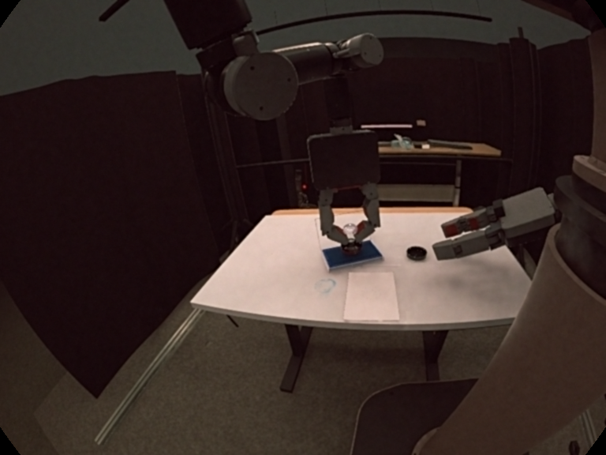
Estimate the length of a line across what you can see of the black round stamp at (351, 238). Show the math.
True span: about 7.2 cm
Edges: (351, 223), (351, 254)
Span in the image = 254 - 223 = 31 px
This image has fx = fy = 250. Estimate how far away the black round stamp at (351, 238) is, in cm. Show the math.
Distance from the camera = focal length * true span / span in the image = 250 * 7.2 / 31 = 58.1 cm
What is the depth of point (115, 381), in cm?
86.2
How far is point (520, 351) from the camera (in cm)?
15.1
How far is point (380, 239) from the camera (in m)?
0.672
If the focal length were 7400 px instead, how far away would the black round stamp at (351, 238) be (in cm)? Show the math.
Distance from the camera = focal length * true span / span in the image = 7400 * 7.2 / 31 = 1718.7 cm
